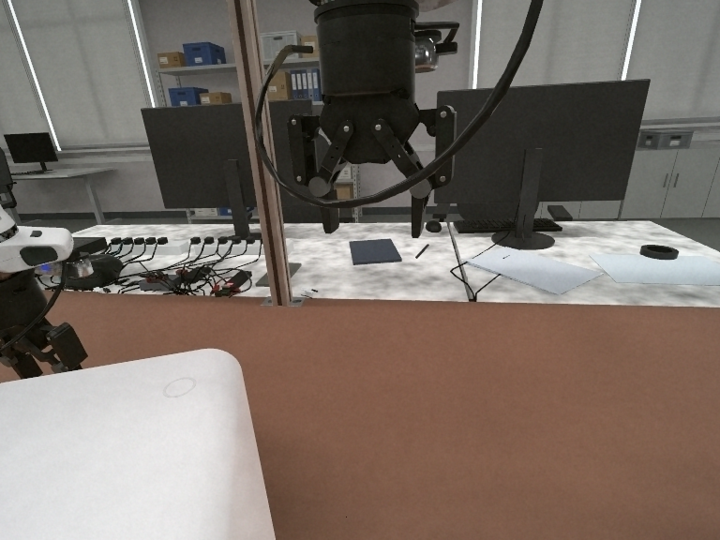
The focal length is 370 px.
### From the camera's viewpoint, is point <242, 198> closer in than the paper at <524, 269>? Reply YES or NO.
NO.

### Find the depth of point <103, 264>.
~111.0 cm.

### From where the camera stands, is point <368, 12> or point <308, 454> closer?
Point <368, 12>.

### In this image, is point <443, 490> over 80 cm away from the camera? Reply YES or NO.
NO.

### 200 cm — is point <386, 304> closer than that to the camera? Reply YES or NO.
YES.

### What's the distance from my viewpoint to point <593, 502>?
~40.5 cm.

